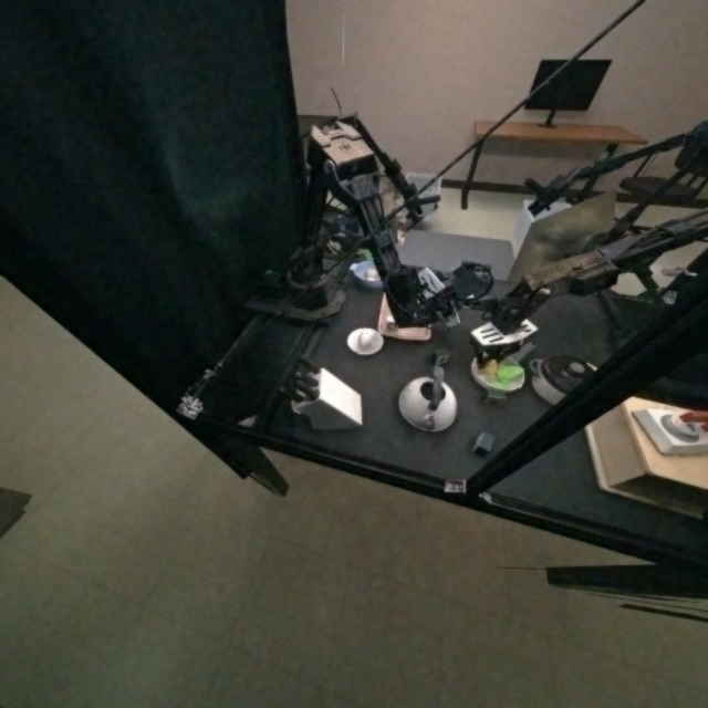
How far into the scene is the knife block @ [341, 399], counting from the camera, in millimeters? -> Somewhere near 510 millimetres.
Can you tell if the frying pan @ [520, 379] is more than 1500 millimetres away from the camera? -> No
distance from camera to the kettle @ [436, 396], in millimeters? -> Depth: 481 millimetres.
